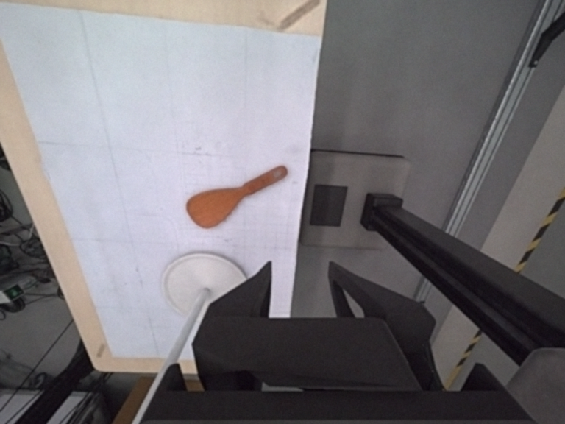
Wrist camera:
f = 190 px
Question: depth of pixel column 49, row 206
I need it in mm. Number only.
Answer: 418

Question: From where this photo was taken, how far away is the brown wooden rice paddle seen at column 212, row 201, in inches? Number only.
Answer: 15.5

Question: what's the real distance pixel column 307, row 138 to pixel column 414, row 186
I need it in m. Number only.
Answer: 0.996

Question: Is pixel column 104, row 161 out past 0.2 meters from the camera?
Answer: Yep

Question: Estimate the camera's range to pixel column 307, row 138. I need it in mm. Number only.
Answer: 361

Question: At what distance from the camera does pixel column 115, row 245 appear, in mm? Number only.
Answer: 432

